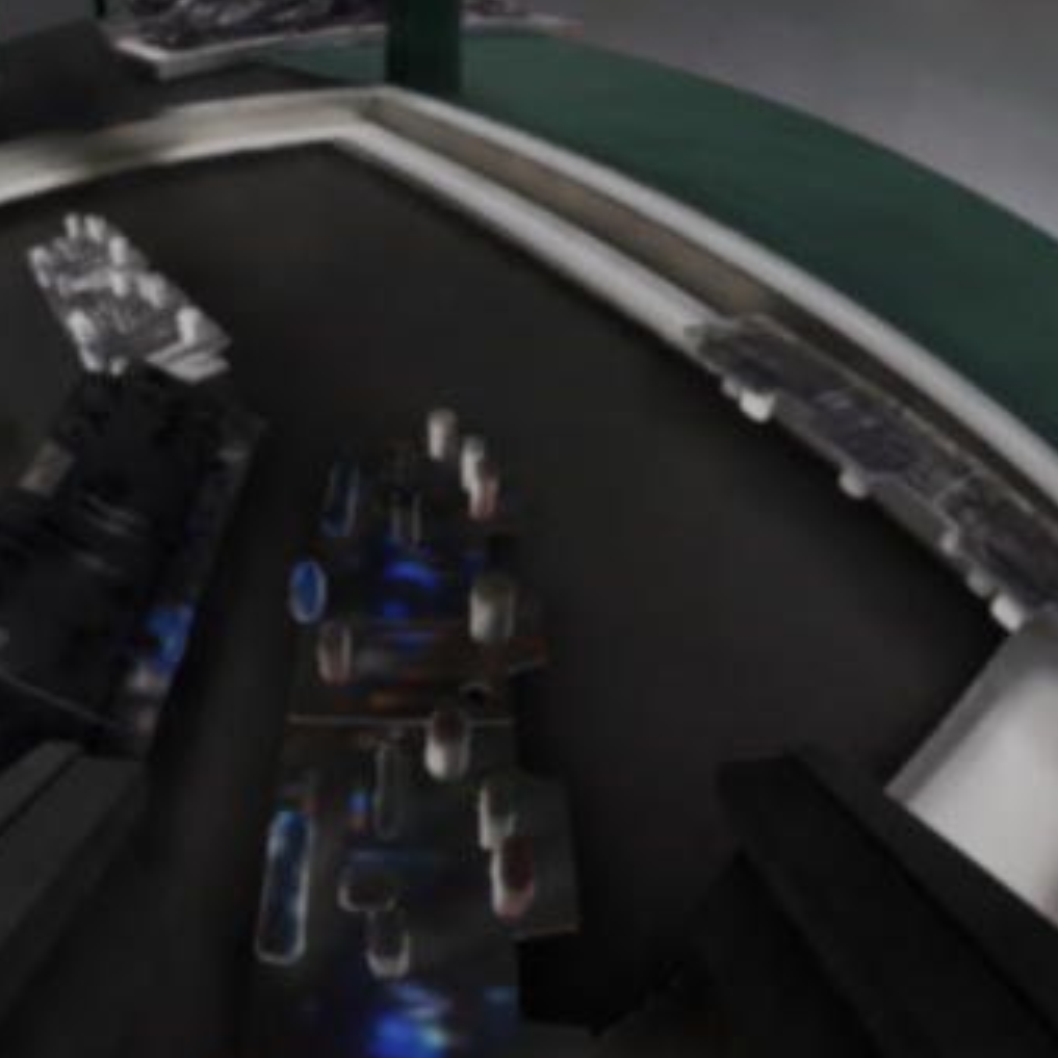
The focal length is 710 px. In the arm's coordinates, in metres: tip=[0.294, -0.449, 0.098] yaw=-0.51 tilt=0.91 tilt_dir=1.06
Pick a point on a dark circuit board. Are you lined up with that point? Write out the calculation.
Dark circuit board: at (441, 607)
Where the gripper would land if lowered straight down: (431, 879)
Offset right in the image ≈ 0.002 m
Offset up in the image ≈ 0.048 m
Image right, in the arm's axes = (cos(yaw), sin(yaw)) = (cos(-0.51), sin(-0.51)) = (0.873, -0.488)
Image up, in the arm's axes = (-sin(yaw), cos(yaw)) = (0.488, 0.873)
Move = offset right × image right + offset up × image up = 0.002 × (0.873, -0.488) + 0.048 × (0.488, 0.873) = (0.025, 0.041) m
New position = tip + move = (0.294, -0.449) + (0.025, 0.041) = (0.319, -0.408) m
Distance to move = √(0.025² + 0.041²) = 0.048 m
Lined up (within 0.02 m)? 0.048 ≥ 0.02, so no
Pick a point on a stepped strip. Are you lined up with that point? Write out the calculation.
Stepped strip: at (872, 419)
Where the gripper would land if lowered straight down: (431, 879)
Offset right in the image ≈ 0.101 m
Offset up in the image ≈ 0.091 m
Image right, in the arm's axes = (cos(yaw), sin(yaw)) = (cos(-0.51), sin(-0.51)) = (0.873, -0.488)
Image up, in the arm's axes = (-sin(yaw), cos(yaw)) = (0.488, 0.873)
Move = offset right × image right + offset up × image up = 0.101 × (0.873, -0.488) + 0.091 × (0.488, 0.873) = (0.133, 0.030) m
New position = tip + move = (0.294, -0.449) + (0.133, 0.030) = (0.427, -0.419) m
Distance to move = √(0.133² + 0.030²) = 0.136 m
Lined up (within 0.02 m)? 0.136 ≥ 0.02, so no
